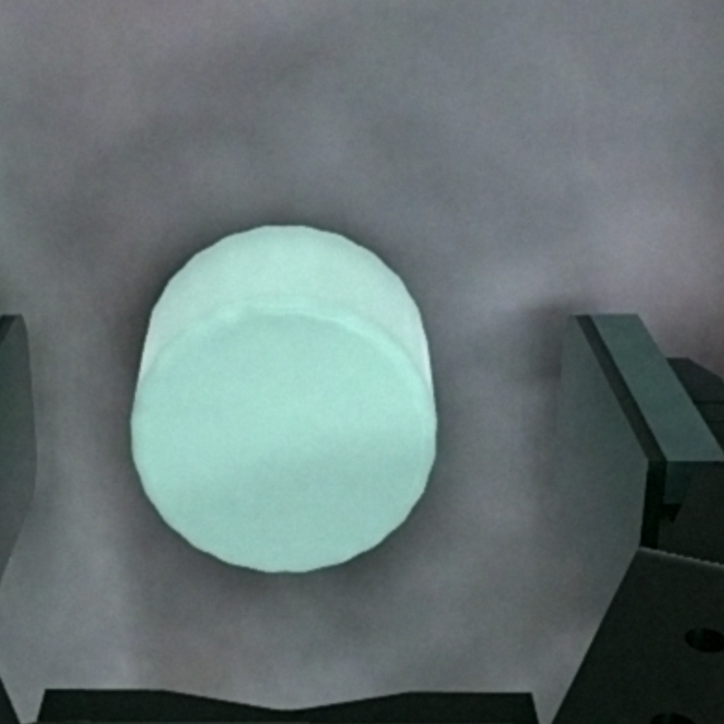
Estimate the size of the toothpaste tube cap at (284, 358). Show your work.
Actual size ≈ 3.7 cm
Edge pixels: (284, 226), (284, 570)
Size in the image = 570 - 226 = 344 px
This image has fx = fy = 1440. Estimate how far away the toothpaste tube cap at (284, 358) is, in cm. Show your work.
Distance = focal length · actual size / size in the image = 1440 · 3.7 / 344 = 15.5 cm
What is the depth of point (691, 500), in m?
0.110
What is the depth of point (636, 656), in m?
0.083
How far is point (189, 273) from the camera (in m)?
0.157
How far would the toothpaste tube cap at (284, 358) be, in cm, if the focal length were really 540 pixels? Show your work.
Distance = focal length · actual size / size in the image = 540 · 3.7 / 344 = 5.8 cm
